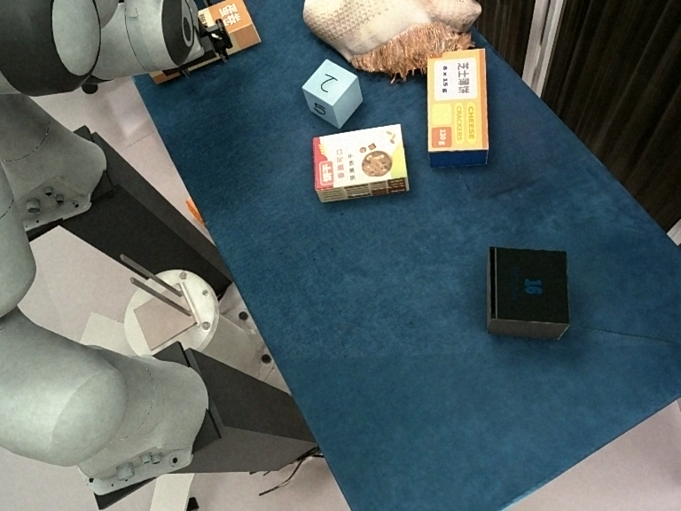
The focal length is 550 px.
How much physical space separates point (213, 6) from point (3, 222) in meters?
0.797

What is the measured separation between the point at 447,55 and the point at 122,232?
735mm

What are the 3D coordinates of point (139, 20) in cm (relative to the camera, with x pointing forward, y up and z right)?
(73.7, 31.5, -27.0)

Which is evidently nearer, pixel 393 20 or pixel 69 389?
pixel 69 389

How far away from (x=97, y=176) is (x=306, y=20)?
486 millimetres

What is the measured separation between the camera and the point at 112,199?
105.2 cm

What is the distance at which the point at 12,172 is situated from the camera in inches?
36.44

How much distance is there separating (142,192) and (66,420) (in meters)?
0.764

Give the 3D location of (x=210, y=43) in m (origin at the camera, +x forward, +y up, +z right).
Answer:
(0.884, 0.341, -0.209)

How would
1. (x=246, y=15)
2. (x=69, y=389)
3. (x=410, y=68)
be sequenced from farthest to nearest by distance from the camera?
(x=246, y=15), (x=410, y=68), (x=69, y=389)

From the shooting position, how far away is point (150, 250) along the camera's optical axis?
1250 millimetres

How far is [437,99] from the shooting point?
0.908 m

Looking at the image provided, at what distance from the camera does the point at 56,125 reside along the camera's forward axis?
932 millimetres

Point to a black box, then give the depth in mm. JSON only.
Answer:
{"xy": [533, 283], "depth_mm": 733}

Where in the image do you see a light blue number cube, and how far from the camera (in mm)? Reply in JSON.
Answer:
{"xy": [337, 83], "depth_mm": 930}

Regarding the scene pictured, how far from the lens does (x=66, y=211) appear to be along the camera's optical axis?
1.003 m

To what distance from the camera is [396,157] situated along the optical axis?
882 millimetres

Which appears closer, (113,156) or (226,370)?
(226,370)

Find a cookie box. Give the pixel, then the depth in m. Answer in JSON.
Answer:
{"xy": [361, 167], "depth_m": 0.887}

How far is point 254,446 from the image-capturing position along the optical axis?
106.4cm
